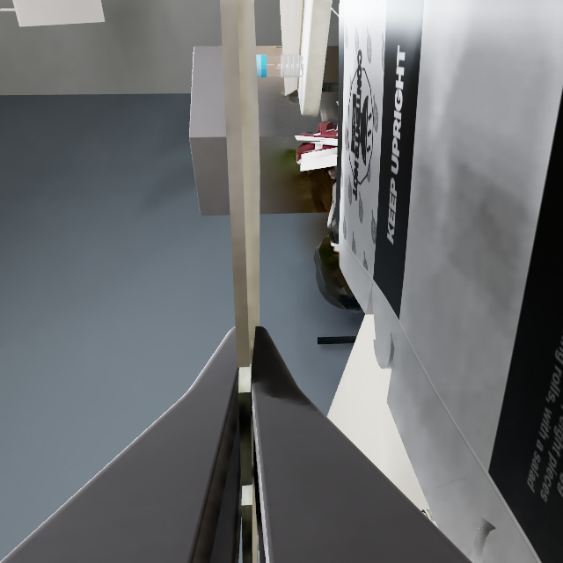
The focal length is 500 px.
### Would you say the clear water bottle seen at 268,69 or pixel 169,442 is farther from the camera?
The clear water bottle seen at 268,69 lies farther out.

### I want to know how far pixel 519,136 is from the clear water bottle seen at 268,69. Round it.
About 1.27m apart.

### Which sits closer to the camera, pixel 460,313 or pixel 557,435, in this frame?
Pixel 557,435 is in front.

